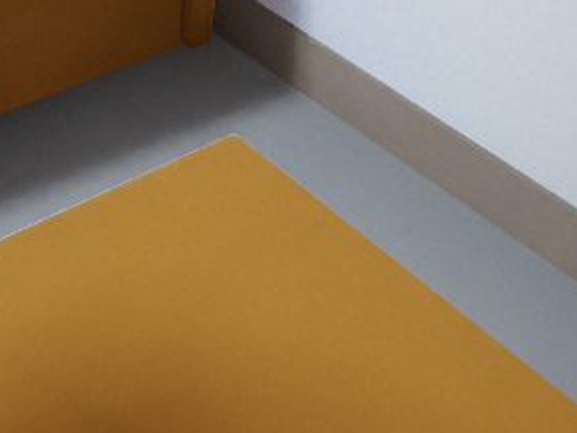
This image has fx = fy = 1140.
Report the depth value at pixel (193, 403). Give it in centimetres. 66 cm.
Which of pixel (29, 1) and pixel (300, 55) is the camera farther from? Pixel (300, 55).
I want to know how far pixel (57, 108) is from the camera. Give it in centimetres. 166 cm.
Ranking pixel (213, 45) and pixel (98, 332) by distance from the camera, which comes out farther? Pixel (213, 45).
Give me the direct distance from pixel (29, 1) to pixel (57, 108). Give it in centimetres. 23 cm.
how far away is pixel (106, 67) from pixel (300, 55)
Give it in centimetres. 30 cm.
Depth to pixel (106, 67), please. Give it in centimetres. 162 cm.
